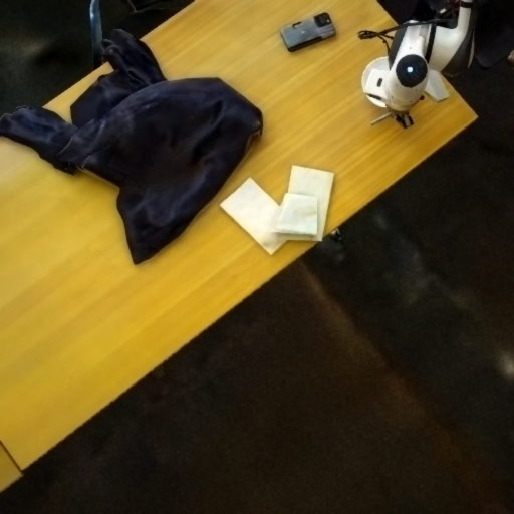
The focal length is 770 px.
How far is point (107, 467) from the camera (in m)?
2.641
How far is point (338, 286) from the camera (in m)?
2.784
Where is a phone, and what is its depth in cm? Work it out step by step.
Location: (318, 30)
Edge pixels: (284, 41), (333, 23)
Size in the image = √((333 - 284)² + (41 - 23)²) = 52 px
Actual size ≈ 15.0 cm
Depth = focal length × actual size / size in the image = 770 × 15.0 / 52 = 222.1 cm
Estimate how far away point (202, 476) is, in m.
2.644
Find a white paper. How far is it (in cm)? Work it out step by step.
Location: (250, 207)
Edge pixels: (234, 190), (286, 241)
Size in the image = √((286 - 234)² + (241 - 190)²) = 73 px
Actual size ≈ 19.6 cm
Depth = focal length × actual size / size in the image = 770 × 19.6 / 73 = 206.7 cm
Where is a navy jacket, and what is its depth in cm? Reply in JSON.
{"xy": [157, 164], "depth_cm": 204.0}
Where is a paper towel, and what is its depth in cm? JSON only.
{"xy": [301, 183], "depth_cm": 208.1}
